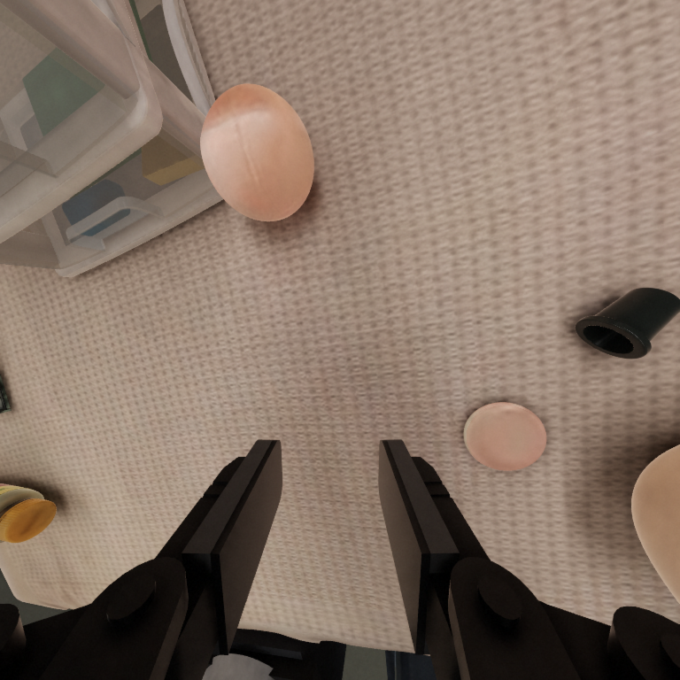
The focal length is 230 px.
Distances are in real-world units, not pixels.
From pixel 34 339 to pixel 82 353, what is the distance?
2.89 inches

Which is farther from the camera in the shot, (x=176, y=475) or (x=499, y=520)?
(x=176, y=475)

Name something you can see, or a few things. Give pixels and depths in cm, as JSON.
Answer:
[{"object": "pink disc", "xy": [484, 429], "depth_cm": 15.4}, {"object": "pink ball", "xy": [258, 155], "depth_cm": 10.9}, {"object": "black cap", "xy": [641, 320], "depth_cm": 11.1}]

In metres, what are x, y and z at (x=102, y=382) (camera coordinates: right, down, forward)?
(-0.252, 0.045, 0.239)

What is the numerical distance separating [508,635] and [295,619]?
325mm

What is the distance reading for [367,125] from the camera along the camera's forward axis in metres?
0.147

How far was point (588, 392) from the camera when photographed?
14.3 cm

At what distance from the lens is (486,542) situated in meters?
0.172

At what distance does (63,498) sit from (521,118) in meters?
0.580

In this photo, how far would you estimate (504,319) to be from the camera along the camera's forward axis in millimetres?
147

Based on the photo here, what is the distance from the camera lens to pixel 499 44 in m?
0.127

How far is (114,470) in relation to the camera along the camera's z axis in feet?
0.834

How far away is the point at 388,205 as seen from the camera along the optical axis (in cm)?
15.1

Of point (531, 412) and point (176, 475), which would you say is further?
point (176, 475)

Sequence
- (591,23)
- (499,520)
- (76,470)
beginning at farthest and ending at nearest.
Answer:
(76,470) > (499,520) > (591,23)

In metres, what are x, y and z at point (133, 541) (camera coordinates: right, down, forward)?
(-0.245, 0.239, 0.268)

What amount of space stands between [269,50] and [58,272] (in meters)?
0.265

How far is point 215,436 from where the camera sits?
0.215m
